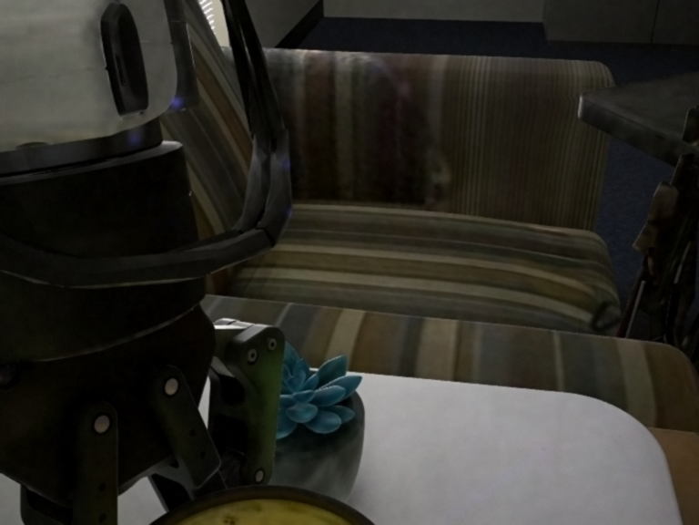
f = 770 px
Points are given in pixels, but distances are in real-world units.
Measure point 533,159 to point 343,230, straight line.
Around 296 millimetres

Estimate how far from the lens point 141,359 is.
Around 233 millimetres

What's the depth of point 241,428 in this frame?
Around 286 millimetres

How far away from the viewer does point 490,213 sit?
Around 1175 millimetres

